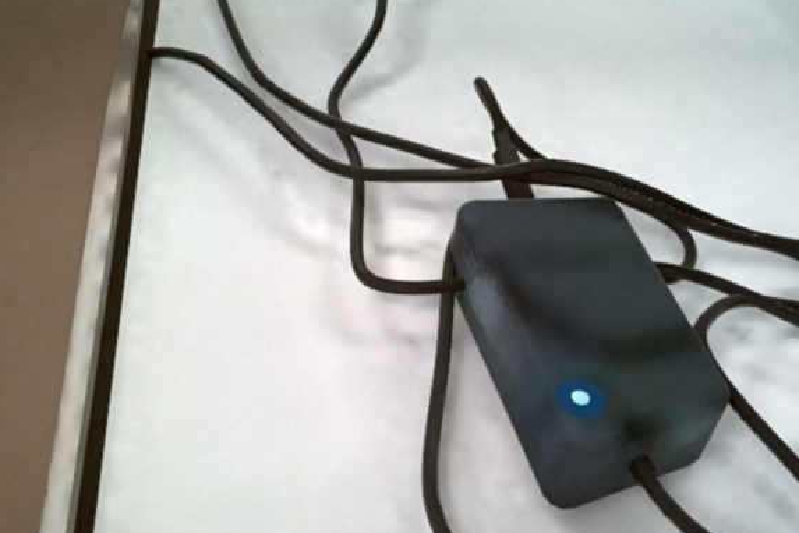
Quick check: width of the black power adapter seen at (548, 289)? A rough figure will do. Say it as you would aloud.
five centimetres

Please report the distance between the lens and the black power adapter seen at (548, 289). A rough figure will do. Say it as you would aloud.
twenty-eight centimetres

